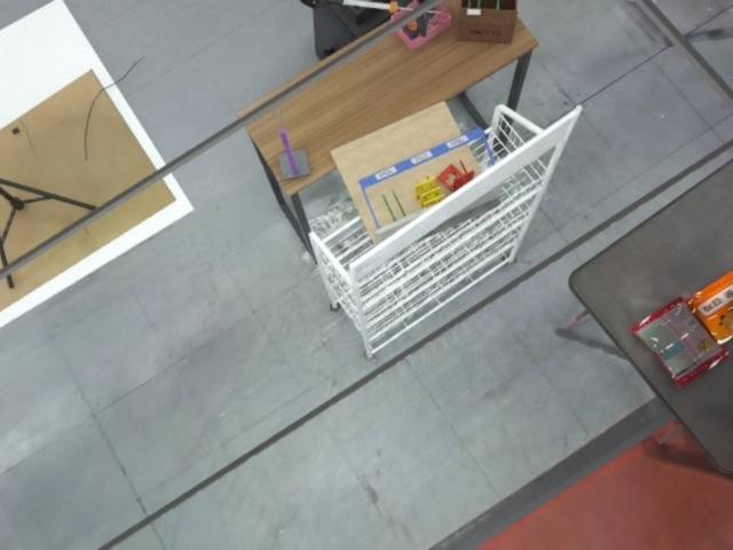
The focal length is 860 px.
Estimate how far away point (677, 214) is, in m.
2.752
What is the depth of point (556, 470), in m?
3.283
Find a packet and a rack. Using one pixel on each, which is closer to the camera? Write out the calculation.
Packet: pixel (672, 324), depth: about 261.3 cm
Rack: pixel (545, 135), depth: about 212.7 cm
Compare the depths: 212.7 < 261.3
Closer to the camera: rack
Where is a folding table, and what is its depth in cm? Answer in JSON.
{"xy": [628, 290], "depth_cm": 270.9}
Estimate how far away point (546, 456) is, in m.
3.300
